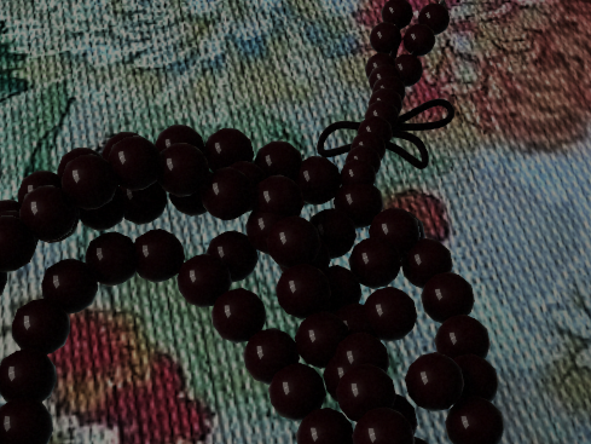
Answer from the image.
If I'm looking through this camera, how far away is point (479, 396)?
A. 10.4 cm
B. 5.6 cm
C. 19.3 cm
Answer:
A.
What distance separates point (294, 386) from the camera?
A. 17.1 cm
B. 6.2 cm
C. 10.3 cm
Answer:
C.
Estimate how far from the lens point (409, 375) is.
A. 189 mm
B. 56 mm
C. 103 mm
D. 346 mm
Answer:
C.
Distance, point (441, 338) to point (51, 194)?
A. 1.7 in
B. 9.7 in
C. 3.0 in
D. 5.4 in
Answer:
A.
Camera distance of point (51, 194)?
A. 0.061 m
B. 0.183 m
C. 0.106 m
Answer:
C.
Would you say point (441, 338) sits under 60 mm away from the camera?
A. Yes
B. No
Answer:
B.
